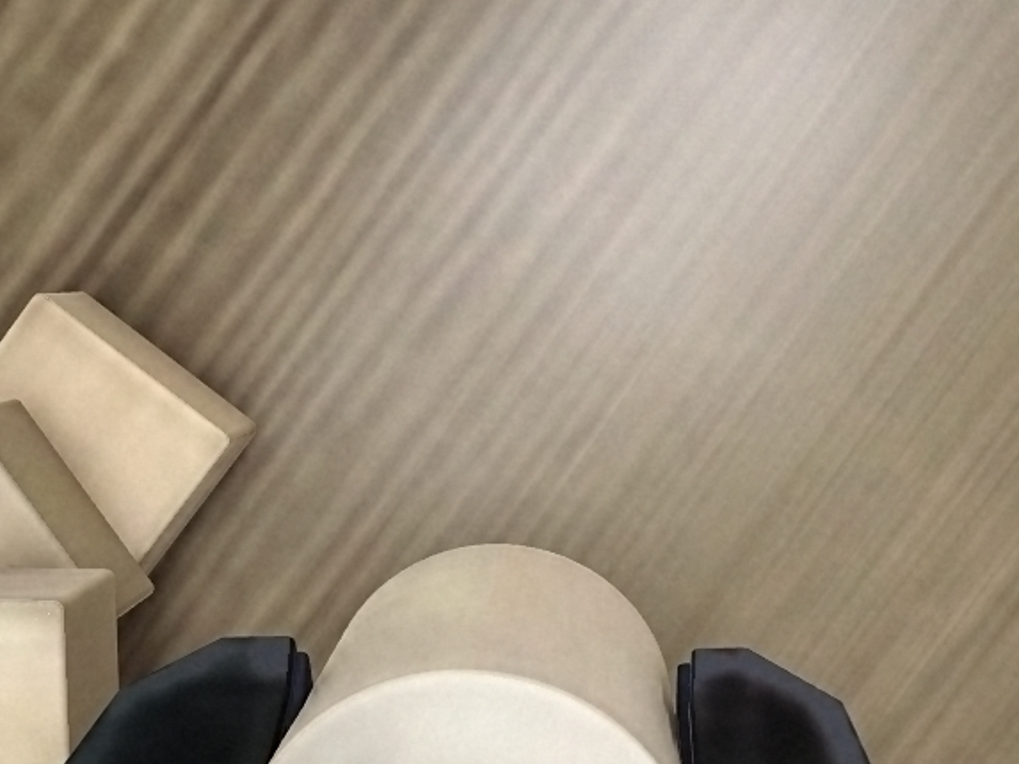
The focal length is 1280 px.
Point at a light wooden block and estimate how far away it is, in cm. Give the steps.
Pixel: (136, 448)
Edge pixels: (0, 344), (204, 501)
Apparent size = √((204 − 0)² + (501 − 344)²) = 257 px
True size ≈ 3.1 cm
Depth = focal length × true size ÷ apparent size = 1280 × 3.1 ÷ 257 = 15.4 cm
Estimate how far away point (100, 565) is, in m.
0.151
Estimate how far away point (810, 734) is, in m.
0.086
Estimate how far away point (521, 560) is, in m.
0.101
